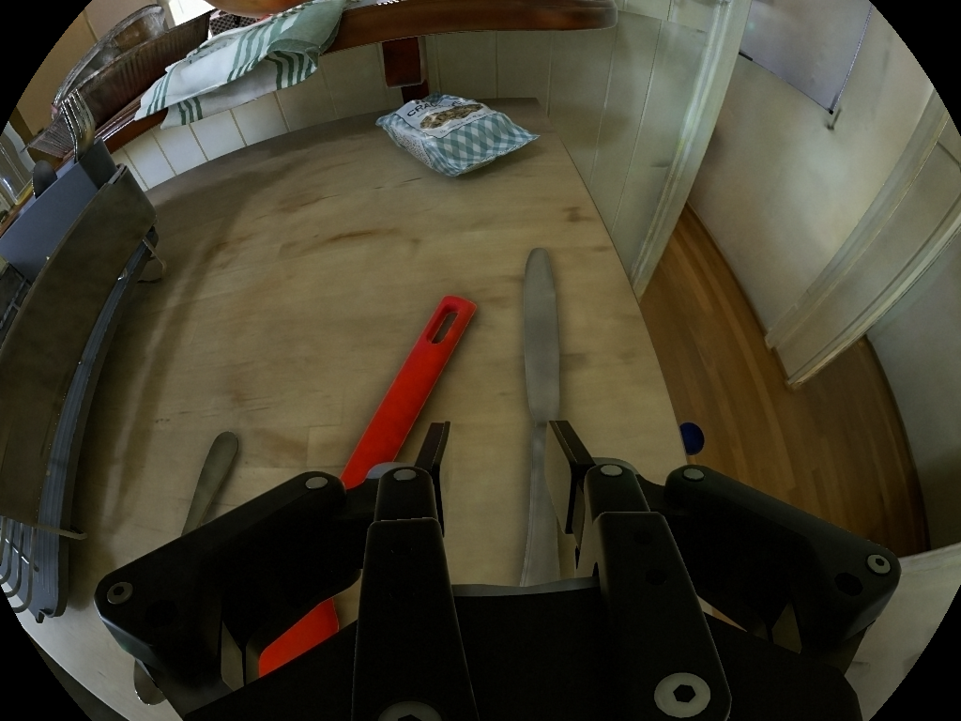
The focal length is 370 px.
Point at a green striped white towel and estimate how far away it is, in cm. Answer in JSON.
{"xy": [226, 59], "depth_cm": 19.3}
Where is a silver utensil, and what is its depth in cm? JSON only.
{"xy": [199, 508], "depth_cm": 15.2}
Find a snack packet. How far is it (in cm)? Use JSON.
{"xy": [443, 140], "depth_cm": 25.8}
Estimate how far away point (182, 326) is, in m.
0.228
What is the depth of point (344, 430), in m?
0.185
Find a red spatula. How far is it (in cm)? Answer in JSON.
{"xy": [385, 421], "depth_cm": 17.6}
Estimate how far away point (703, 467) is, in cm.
7.3
